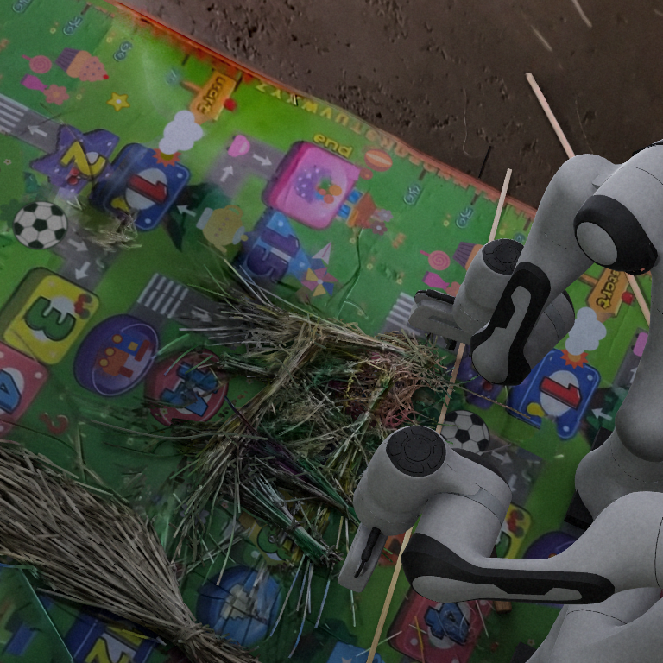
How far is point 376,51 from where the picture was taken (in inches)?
129.89

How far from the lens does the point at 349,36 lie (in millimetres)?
3305

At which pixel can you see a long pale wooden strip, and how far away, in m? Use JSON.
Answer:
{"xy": [391, 588], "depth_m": 2.794}

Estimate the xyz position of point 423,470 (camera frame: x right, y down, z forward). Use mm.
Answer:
(110, 166, 2205)

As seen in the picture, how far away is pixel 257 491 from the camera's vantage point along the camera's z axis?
111.04 inches

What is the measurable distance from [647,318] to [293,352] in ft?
2.05

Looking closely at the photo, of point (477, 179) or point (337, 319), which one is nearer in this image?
point (337, 319)

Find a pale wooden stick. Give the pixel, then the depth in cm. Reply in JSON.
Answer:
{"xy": [539, 94], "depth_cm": 329.9}

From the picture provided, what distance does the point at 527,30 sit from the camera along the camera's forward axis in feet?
11.09

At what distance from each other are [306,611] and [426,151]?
2.918 feet

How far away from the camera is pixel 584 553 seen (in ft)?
7.04

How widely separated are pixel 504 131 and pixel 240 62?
0.48 m

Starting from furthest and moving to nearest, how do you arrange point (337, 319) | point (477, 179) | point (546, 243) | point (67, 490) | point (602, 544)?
point (477, 179) > point (337, 319) > point (67, 490) > point (546, 243) > point (602, 544)

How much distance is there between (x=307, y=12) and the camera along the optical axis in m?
3.32

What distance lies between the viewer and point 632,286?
10.277 feet

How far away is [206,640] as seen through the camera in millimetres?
2655

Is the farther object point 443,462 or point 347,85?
point 347,85

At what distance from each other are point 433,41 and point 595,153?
35.6 cm

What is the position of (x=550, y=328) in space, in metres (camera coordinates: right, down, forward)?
(0.325, -0.004, 2.751)
